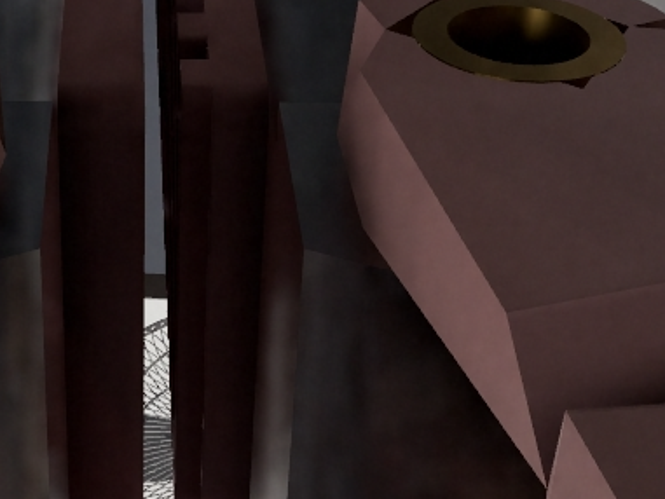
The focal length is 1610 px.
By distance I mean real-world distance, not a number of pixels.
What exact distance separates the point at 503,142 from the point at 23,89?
0.063 feet

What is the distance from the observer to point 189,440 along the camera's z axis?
0.064 m

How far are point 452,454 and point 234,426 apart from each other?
17mm

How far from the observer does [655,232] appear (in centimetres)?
3.7

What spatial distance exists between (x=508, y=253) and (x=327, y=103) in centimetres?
1.7

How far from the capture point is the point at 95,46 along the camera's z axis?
0.058 m

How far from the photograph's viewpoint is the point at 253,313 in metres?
0.060

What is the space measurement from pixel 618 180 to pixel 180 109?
21mm

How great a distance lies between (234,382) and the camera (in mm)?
61

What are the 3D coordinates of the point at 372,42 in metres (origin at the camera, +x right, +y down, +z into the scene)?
(0.001, -0.006, 0.047)

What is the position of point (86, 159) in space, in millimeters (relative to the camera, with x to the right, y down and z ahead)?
(-9, -3, 56)

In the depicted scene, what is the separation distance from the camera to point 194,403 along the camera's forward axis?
0.063 m

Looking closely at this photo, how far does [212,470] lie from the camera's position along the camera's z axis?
0.063m

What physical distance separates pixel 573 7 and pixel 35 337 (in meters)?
0.018

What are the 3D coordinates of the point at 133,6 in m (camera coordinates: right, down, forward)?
(-0.008, -0.009, 0.061)

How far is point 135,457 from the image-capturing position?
0.206 feet

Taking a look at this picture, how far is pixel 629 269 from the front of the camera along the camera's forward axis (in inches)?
1.41
